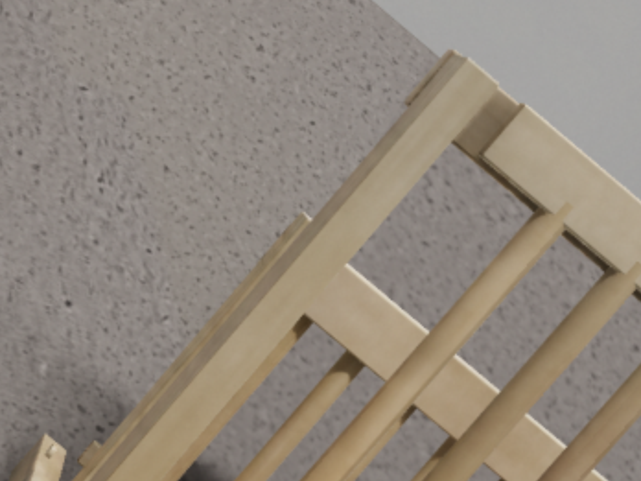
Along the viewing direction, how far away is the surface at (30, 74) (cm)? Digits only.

74.4

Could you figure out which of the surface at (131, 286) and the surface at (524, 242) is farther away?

surface at (131, 286)

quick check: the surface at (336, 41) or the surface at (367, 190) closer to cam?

surface at (367, 190)

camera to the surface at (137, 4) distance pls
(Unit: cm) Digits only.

78.5

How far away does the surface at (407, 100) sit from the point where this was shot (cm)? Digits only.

48.8

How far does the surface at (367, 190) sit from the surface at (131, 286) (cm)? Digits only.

27.4

